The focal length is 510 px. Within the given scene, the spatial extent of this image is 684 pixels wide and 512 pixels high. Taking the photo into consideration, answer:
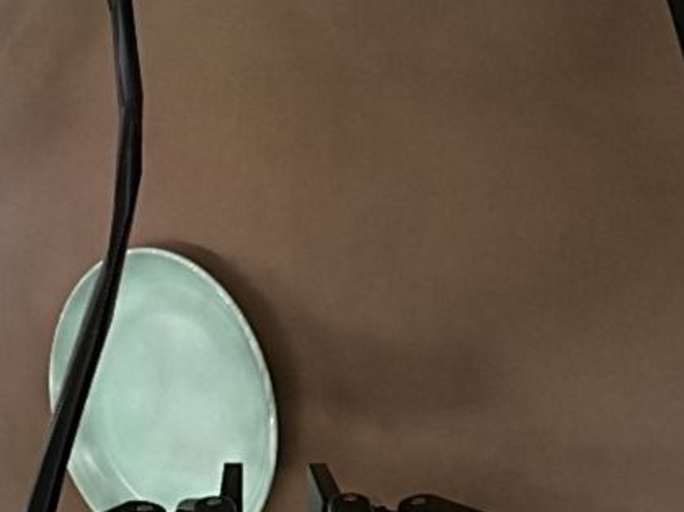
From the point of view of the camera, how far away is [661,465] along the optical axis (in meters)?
0.184

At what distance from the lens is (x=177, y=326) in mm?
295

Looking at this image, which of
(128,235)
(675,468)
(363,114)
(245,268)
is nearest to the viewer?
(128,235)

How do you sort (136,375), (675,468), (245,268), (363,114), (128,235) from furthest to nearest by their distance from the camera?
(136,375), (245,268), (363,114), (675,468), (128,235)

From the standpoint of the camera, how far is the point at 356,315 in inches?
9.94

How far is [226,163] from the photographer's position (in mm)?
294

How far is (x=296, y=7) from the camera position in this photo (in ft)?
0.919

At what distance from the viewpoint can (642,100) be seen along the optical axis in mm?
198

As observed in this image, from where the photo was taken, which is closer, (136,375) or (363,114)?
(363,114)

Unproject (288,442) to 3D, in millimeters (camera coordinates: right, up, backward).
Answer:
(-27, -102, -263)

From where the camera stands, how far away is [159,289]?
0.301 m

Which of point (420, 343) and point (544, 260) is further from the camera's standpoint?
point (420, 343)

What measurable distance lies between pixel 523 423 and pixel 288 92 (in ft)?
0.696

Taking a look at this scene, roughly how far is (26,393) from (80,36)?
0.327 meters

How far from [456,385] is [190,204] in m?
0.190

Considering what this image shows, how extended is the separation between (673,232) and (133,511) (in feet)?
0.742

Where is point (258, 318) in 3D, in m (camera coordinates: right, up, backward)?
(-0.046, -0.035, -0.277)

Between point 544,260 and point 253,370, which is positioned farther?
point 253,370

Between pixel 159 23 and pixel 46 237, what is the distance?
0.202 m

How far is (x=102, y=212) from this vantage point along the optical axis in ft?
1.132

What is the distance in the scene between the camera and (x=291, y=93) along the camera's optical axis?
277mm

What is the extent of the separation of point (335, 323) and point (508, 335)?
87mm

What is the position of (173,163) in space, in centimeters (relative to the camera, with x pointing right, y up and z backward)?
(-10.8, 6.1, -31.4)
